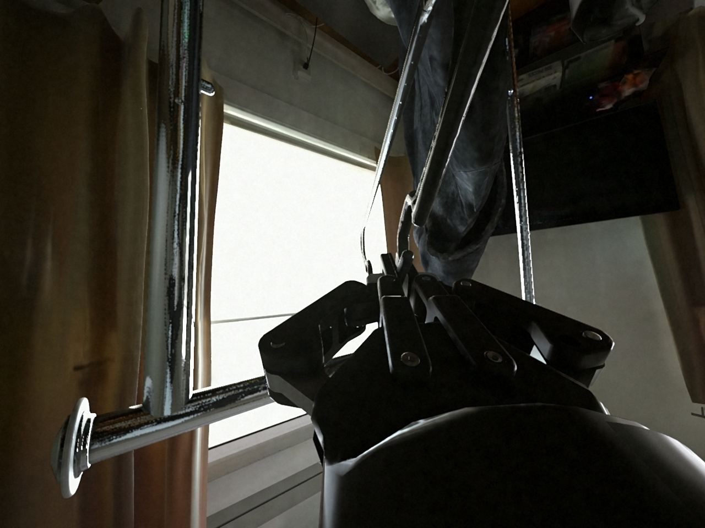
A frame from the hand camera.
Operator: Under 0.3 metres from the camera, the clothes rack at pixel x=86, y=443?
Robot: yep
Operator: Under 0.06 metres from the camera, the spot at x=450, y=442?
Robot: yep
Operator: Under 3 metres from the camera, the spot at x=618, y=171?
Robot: yep
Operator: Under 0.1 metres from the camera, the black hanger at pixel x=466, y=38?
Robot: yep
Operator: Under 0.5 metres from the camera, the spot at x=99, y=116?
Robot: nope
